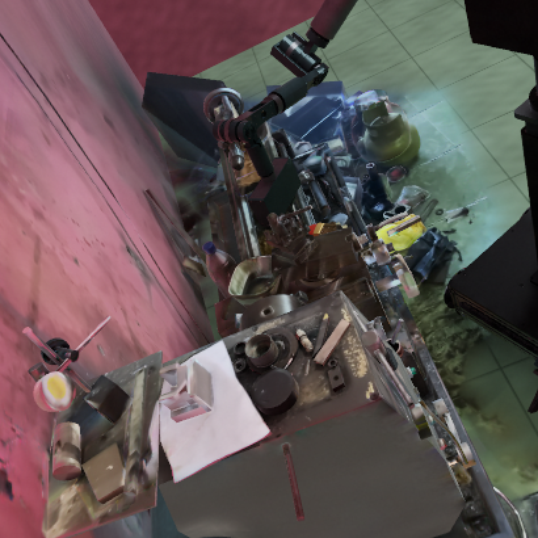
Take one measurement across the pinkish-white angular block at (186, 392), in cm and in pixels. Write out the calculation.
Physical span ≈ 8.1 cm
Opposite edges: (177, 363), (195, 417)
Apparent span = √((195 − 177)² + (417 − 363)²) = 57 px
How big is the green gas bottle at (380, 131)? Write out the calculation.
Physical span ≈ 32.7 cm
Opposite edges: (367, 92), (390, 159)
Apparent span = √((390 − 367)² + (159 − 92)²) = 71 px
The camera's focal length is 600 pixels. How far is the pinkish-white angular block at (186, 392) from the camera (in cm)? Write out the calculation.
Distance = focal length × physical span / apparent span = 600 × 8.1 / 57 = 85.3 cm
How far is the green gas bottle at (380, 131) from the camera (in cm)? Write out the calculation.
Distance = focal length × physical span / apparent span = 600 × 32.7 / 71 = 276.3 cm
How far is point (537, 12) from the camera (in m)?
1.114
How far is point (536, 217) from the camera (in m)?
1.560
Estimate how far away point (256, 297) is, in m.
1.292
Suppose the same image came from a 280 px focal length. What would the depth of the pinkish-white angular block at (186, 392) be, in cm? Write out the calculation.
Distance = focal length × physical span / apparent span = 280 × 8.1 / 57 = 39.8 cm
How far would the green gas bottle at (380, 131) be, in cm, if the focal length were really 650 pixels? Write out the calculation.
Distance = focal length × physical span / apparent span = 650 × 32.7 / 71 = 299.4 cm
